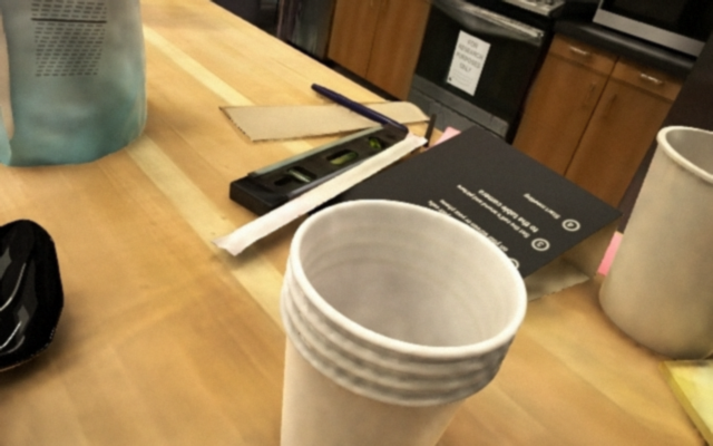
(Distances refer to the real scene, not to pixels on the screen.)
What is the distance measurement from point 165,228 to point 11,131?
12.8 centimetres

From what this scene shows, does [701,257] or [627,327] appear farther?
[627,327]

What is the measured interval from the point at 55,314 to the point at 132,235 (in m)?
0.093

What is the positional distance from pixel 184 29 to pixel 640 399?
71.5 cm

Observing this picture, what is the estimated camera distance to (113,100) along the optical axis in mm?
400

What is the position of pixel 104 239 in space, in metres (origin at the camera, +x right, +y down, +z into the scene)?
(-0.158, 0.010, 0.329)

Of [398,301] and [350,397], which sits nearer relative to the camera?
[350,397]

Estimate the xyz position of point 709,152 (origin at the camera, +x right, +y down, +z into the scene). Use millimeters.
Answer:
(232, -47, 347)

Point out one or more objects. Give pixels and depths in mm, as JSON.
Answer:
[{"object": "dark blue pen", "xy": [383, 119], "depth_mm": 566}, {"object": "long white strip", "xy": [227, 242], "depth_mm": 328}]

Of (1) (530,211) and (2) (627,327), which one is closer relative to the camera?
(2) (627,327)

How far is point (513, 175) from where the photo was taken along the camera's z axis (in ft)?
1.317

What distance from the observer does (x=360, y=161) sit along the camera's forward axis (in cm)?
45.5

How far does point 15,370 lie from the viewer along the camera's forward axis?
239 millimetres

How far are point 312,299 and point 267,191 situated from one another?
24.3 centimetres

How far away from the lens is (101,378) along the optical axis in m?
0.244

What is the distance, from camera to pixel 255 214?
0.382 m

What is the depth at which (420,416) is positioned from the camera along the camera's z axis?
0.541 ft

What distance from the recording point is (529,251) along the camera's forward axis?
345 mm
